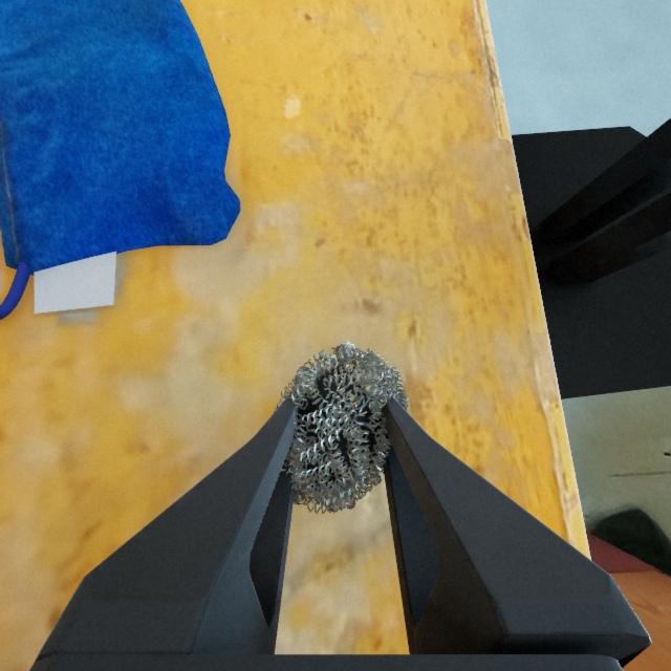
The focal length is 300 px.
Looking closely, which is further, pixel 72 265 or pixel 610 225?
pixel 610 225

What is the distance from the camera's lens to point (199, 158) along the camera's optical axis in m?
0.169

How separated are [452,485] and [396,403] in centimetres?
4.1

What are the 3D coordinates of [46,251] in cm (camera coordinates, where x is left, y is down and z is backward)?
(14.9, -4.3, -15.6)

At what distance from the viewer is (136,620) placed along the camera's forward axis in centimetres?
3.8

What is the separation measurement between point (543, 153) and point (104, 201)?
0.883 metres

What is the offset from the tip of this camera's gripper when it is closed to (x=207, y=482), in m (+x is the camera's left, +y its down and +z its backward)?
(0.028, 0.004, 0.054)

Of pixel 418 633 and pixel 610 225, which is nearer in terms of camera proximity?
pixel 418 633

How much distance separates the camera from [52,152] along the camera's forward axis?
0.552ft

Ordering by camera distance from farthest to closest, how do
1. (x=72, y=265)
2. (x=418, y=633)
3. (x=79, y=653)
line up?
(x=72, y=265), (x=418, y=633), (x=79, y=653)

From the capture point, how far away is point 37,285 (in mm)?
157

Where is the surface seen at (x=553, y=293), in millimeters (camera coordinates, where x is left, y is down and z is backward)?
(-456, -89, -637)

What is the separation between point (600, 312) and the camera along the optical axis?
0.632 metres

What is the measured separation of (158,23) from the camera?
0.186 m

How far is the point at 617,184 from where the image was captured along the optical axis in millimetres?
493

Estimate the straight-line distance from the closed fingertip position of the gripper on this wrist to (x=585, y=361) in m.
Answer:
0.705

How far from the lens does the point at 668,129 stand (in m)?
0.417

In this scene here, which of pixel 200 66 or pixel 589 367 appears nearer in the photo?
pixel 200 66

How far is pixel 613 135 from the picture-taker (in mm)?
718

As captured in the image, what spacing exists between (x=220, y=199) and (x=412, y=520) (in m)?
0.170

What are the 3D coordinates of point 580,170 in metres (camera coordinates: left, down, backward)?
(-0.561, -0.379, -0.697)

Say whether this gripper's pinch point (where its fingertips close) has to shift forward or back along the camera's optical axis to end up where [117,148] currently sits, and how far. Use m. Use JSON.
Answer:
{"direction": "forward", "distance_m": 0.053}

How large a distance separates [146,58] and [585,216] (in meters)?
0.683

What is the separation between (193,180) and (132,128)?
0.163 feet

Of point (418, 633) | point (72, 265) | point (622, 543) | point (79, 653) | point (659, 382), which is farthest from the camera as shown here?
point (622, 543)

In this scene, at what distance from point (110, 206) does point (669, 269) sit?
0.976 meters

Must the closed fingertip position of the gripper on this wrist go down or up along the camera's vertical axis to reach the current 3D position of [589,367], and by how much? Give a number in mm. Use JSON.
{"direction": "down", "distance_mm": 38}
